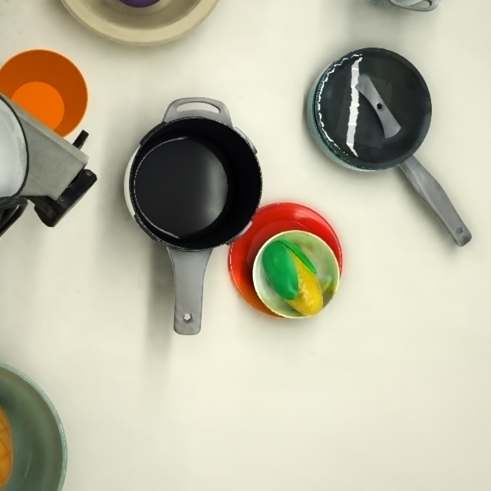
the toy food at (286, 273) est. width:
4.0 centimetres
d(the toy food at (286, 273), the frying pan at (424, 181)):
16.4 centimetres
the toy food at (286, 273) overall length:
7.5 centimetres
